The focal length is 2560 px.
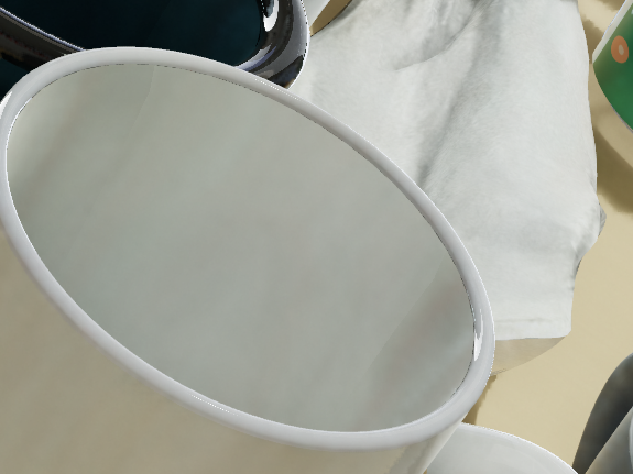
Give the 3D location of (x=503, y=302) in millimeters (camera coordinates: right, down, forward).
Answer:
(44, 15, 596)

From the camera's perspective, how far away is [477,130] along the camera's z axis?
65.9 centimetres

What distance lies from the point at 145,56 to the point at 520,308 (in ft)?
0.596

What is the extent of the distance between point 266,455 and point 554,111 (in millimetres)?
300

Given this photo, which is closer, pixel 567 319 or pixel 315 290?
pixel 315 290

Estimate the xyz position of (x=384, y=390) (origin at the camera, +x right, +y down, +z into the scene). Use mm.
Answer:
(12, 27, 442)

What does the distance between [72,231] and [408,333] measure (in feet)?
0.209

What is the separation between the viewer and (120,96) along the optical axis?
437 millimetres

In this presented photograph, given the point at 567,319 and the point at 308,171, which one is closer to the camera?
the point at 308,171

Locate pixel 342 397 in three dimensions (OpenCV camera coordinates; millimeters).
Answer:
(5, 28, 453)

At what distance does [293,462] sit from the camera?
1.247ft

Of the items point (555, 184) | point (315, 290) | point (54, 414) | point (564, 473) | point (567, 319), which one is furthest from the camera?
point (555, 184)

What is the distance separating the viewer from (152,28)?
1.840ft

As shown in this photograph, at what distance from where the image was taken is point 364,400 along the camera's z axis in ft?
1.467

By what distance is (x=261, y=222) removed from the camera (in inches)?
17.96

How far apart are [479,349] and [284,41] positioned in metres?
0.123

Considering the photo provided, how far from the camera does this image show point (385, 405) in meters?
0.441

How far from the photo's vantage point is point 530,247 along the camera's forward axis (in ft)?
2.037

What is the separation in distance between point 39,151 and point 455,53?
27.0 centimetres

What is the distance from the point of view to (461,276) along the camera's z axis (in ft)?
1.413

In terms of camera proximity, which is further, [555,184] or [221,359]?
[555,184]

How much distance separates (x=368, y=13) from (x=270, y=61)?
0.184 m

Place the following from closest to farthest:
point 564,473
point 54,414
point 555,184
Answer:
1. point 54,414
2. point 564,473
3. point 555,184
